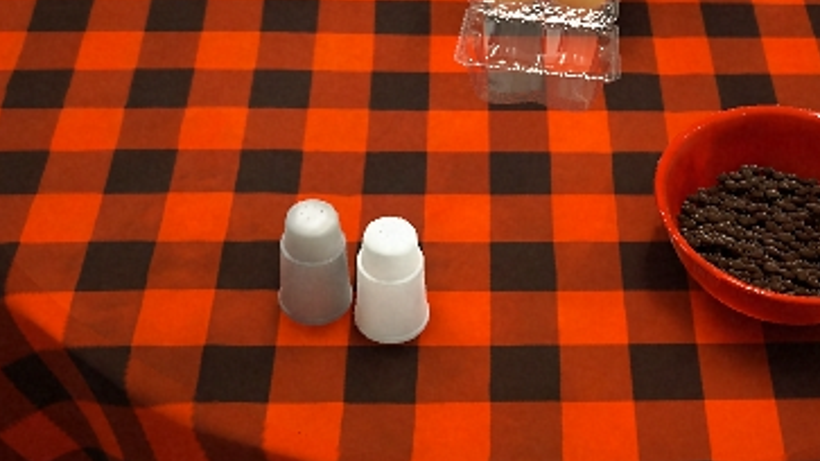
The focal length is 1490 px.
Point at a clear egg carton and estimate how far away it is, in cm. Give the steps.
Pixel: (509, 35)
Edge pixels: (465, 10), (613, 21)
Apparent size = sqrt((613 - 465)**2 + (21 - 10)**2) = 148 px
Real size ~ 10.5 cm
Depth = focal length * real size / apparent size = 1490 * 10.5 / 148 = 105.7 cm
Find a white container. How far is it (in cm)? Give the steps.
Pixel: (407, 310)
Edge pixels: (357, 280), (424, 280)
Apparent size = 424 - 357 = 67 px
Real size ~ 3.8 cm
Depth = focal length * real size / apparent size = 1490 * 3.8 / 67 = 84.5 cm
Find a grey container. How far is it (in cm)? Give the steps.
Pixel: (317, 240)
Edge pixels: (280, 262), (347, 262)
Apparent size = 347 - 280 = 67 px
Real size ~ 3.8 cm
Depth = focal length * real size / apparent size = 1490 * 3.8 / 67 = 84.5 cm
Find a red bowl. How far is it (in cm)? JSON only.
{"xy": [733, 143], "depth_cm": 94.8}
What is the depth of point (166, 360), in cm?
83.7
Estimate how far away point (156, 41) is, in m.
1.048
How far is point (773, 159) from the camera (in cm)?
95.7
